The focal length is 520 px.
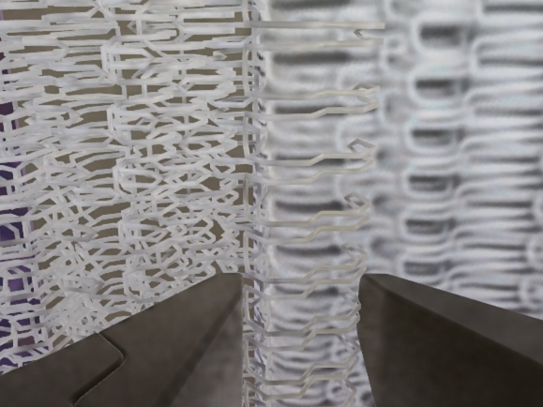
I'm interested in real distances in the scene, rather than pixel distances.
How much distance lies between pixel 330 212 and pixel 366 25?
2.5 cm

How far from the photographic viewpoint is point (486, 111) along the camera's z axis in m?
0.091

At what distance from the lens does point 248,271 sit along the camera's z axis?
0.241ft

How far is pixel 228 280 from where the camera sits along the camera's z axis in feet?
0.240

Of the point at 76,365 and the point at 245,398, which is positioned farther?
the point at 245,398

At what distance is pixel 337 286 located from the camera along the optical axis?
0.097 meters

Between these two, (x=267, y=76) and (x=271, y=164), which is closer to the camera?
(x=271, y=164)

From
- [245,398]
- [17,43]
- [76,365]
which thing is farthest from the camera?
[245,398]

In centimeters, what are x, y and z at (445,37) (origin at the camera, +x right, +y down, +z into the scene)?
(2.8, -2.7, 8.4)

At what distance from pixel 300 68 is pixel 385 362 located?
46 millimetres

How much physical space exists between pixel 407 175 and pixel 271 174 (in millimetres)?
24

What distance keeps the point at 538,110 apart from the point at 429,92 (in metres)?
0.020

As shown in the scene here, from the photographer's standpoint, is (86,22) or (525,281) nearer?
(86,22)

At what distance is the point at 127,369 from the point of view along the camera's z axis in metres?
0.037

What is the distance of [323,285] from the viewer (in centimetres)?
9.6

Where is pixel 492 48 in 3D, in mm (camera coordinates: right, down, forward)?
(37, -26, 87)

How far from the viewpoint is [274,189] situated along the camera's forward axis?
93 millimetres

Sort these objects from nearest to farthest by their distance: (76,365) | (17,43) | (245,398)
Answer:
(76,365) < (17,43) < (245,398)

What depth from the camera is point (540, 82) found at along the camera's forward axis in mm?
88

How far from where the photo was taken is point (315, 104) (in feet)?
0.277

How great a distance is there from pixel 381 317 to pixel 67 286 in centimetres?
4.6

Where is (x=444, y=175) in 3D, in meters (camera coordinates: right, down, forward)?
(0.030, -0.005, 0.092)

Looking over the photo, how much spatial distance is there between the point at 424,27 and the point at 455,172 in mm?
26
